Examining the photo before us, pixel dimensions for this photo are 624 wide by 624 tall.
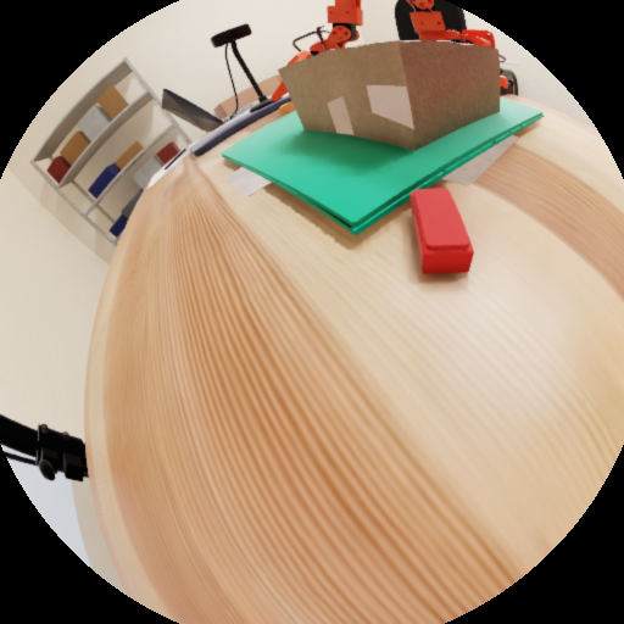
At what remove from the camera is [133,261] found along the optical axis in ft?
0.606

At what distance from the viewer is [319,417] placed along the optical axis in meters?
0.058

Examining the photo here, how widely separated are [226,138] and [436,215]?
0.442m

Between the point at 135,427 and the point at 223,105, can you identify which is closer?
the point at 135,427

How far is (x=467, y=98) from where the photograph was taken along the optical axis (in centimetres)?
7.0

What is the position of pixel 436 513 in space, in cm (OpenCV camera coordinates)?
(3.0, 4.8, 3.5)

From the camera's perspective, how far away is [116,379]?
4.11 inches

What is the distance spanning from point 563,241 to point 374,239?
0.262ft

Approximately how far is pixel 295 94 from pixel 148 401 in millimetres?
215

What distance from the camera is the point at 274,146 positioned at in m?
0.151

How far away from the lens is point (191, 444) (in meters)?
0.067

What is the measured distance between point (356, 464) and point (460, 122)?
0.547 feet

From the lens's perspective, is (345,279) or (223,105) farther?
(223,105)

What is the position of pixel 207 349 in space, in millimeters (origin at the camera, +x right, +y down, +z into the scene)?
(-41, 15, 85)

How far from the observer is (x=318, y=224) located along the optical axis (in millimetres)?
96

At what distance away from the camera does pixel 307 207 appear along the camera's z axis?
105 millimetres

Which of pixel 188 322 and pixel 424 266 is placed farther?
pixel 188 322
